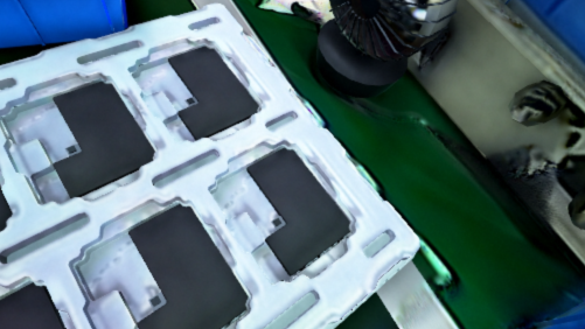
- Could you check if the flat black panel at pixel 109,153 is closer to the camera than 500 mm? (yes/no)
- yes
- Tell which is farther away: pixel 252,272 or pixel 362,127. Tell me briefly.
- Between pixel 362,127 and pixel 252,272, the one that lies farther from the camera is pixel 362,127.
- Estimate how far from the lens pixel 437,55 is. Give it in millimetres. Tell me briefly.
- Relative to the camera, pixel 437,55 sits at a depth of 319 mm.
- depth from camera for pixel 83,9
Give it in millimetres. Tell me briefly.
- The camera sees pixel 83,9 at a depth of 257 mm.
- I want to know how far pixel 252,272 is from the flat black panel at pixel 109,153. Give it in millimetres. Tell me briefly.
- The 3D distance between pixel 252,272 and the flat black panel at pixel 109,153 comes to 130 mm.
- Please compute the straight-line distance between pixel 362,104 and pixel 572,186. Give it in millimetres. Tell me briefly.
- Measured point to point, pixel 362,104 and pixel 572,186 are 179 mm apart.
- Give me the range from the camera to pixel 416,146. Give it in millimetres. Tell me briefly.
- Pixel 416,146 appears at a camera distance of 309 mm.
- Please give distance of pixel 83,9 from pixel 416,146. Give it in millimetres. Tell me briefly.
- Going straight from pixel 83,9 to pixel 416,146 covers 300 mm.
